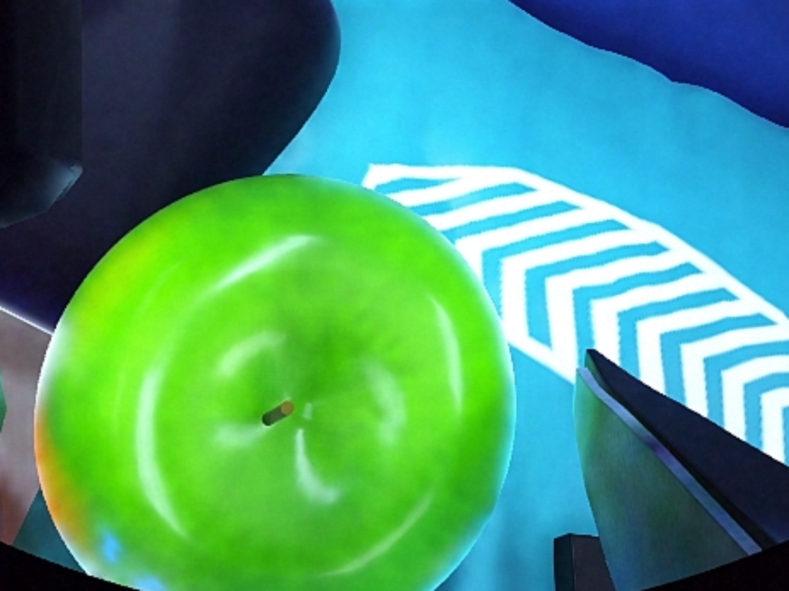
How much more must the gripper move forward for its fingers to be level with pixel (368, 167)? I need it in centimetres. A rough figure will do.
7 cm
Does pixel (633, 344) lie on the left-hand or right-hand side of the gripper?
right
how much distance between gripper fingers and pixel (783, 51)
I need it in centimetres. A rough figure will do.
20 cm
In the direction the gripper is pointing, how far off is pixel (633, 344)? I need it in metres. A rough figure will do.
0.05 m
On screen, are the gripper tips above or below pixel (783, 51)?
below
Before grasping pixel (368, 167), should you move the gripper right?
yes
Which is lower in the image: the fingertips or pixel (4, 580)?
pixel (4, 580)
